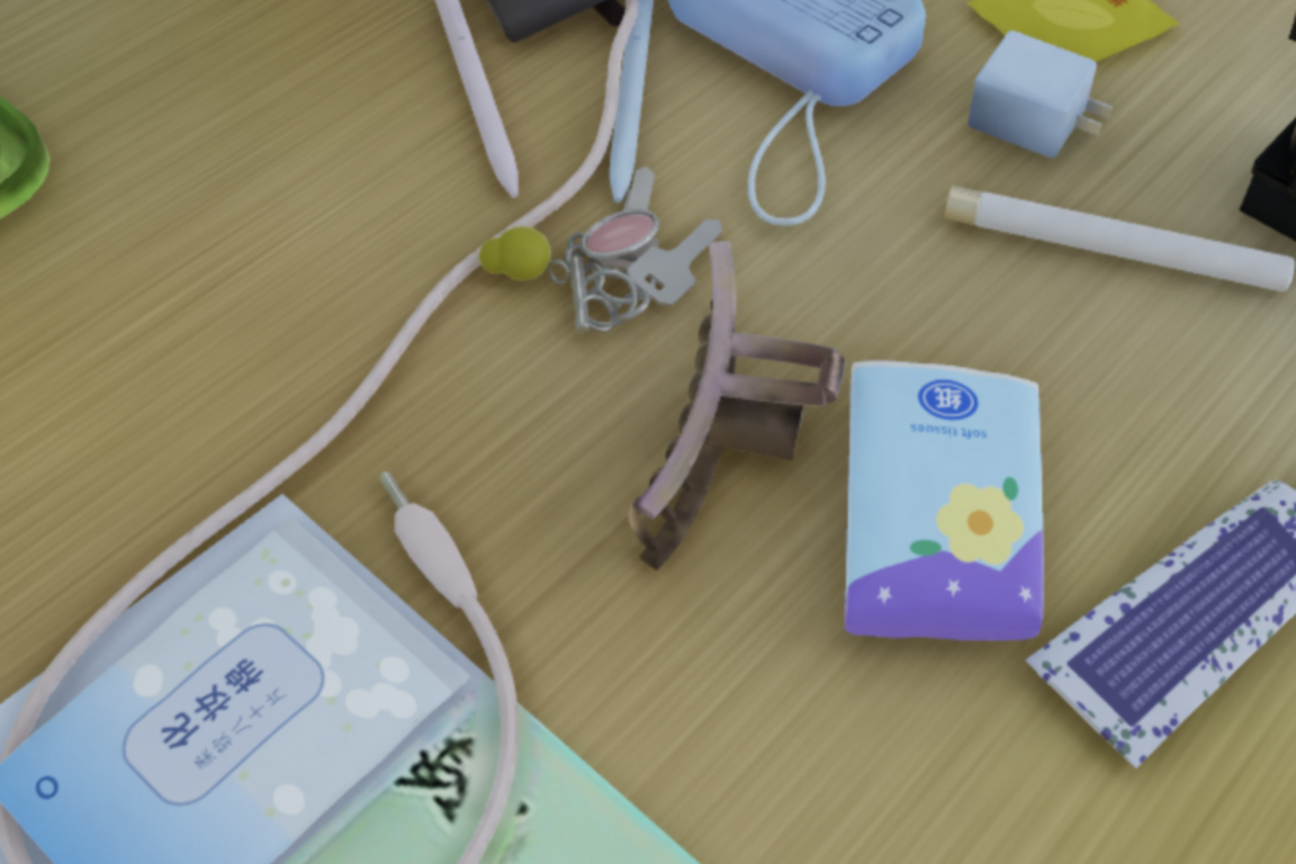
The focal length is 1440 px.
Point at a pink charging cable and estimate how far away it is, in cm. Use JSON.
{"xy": [456, 575], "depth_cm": 47.3}
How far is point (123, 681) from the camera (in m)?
0.44
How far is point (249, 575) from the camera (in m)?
0.46
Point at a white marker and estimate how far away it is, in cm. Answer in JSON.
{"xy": [1187, 256], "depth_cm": 56.8}
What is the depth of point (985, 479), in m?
0.47
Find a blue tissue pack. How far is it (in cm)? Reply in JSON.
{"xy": [971, 445], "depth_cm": 48.0}
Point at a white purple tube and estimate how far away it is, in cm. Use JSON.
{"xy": [1169, 612], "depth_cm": 46.8}
